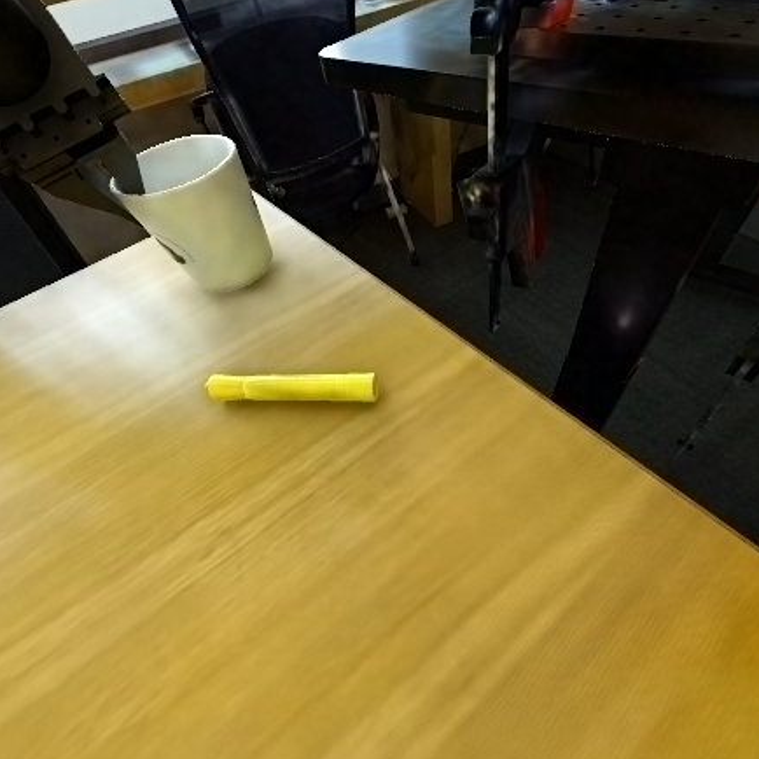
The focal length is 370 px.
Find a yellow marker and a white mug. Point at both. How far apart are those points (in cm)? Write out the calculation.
Yellow marker: at (315, 382), depth ≈ 24.1 cm
White mug: at (201, 238), depth ≈ 28.4 cm
Gap in the image plane ≈ 15.3 cm
Depth gap = 28.4 − 24.1 = 4.3 cm
Distance = √(gap in the image plane² + depth gap²) = √(15.3² + 4.3²) = 15.9 cm
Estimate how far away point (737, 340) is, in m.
1.15
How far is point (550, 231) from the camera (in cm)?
155.1
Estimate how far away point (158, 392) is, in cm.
27.7
